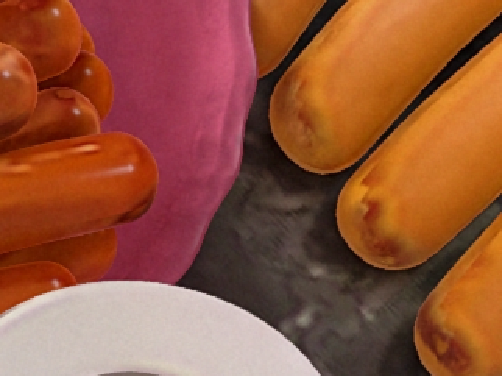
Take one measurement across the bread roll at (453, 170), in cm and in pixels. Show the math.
Physical size ≈ 3.2 cm
Endpoints: (405, 118), (486, 205)
Apparent size = √((486 − 405)² + (205 − 118)²) = 119 px
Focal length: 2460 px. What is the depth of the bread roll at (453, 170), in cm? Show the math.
Distance from the camera = focal length × physical size ÷ apparent size = 2460 × 3.2 ÷ 119 = 66.2 cm
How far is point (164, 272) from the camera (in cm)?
64.2
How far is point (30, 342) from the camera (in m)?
0.468
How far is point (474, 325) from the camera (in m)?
0.649
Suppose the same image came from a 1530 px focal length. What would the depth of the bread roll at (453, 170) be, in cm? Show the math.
Distance from the camera = focal length × physical size ÷ apparent size = 1530 × 3.2 ÷ 119 = 41.1 cm
